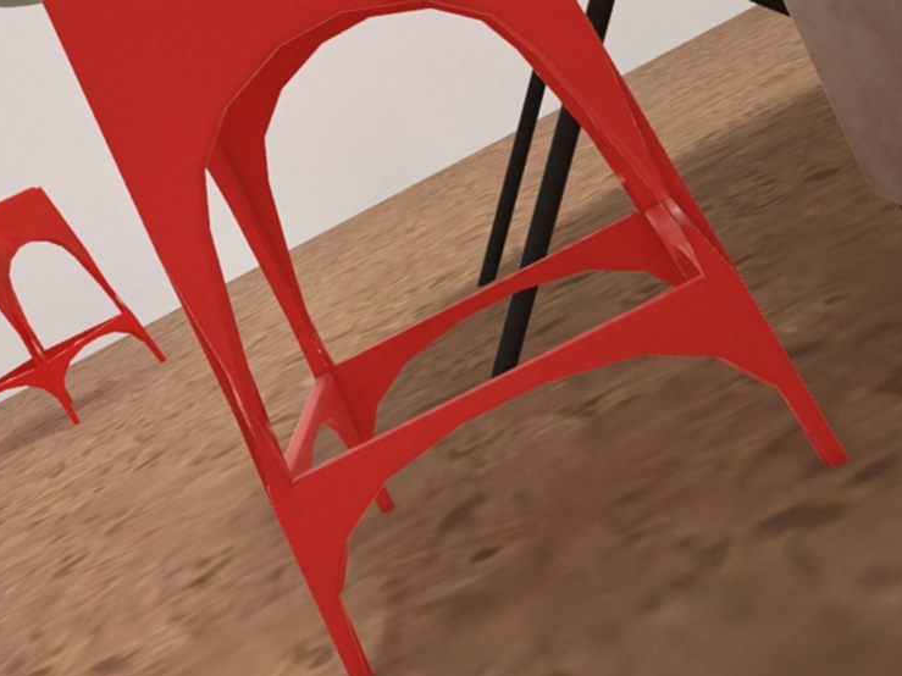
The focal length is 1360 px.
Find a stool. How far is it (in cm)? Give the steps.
Location: (180, 71)
Opposite edges: (200, 344), (656, 136)
Span in the image = √((656 − 200)² + (344 − 136)²) = 501 px
Physical span ≈ 29.1 cm
Depth = focal length × physical span / span in the image = 1360 × 29.1 / 501 = 79.0 cm
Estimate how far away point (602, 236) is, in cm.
107.3
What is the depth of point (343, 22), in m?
1.03
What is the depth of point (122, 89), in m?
0.79
